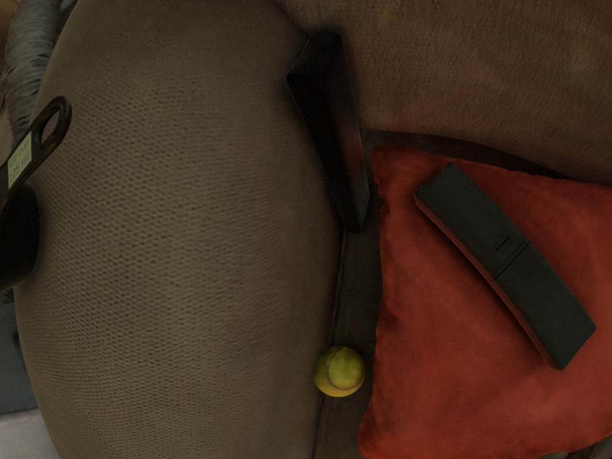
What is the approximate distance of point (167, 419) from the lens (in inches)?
5.26

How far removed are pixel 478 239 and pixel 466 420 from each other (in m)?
0.161

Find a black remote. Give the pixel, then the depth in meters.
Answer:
(321, 84), 0.132 meters

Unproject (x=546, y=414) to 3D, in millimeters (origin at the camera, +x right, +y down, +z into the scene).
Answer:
(225, 174, 149)

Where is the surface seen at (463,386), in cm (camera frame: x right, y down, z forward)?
(12.7, 12.7, 17.5)

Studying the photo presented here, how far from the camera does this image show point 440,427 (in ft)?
0.607

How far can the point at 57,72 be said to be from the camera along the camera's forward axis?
0.113 m

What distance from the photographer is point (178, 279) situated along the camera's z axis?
13.7 cm

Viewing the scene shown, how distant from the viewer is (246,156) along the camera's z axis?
0.150 metres

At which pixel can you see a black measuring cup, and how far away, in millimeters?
(5, 196), 70 millimeters

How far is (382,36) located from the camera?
0.469ft

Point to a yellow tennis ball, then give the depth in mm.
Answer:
[335, 372], 280 mm

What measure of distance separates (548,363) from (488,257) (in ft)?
0.335

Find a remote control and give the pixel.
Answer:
[471,221]

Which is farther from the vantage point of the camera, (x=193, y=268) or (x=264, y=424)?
(x=264, y=424)

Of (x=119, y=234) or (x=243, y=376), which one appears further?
(x=243, y=376)

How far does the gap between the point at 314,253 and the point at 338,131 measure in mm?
107

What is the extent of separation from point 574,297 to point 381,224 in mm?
174

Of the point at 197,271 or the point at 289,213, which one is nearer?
the point at 197,271

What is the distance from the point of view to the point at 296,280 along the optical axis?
209mm

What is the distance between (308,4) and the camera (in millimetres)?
136
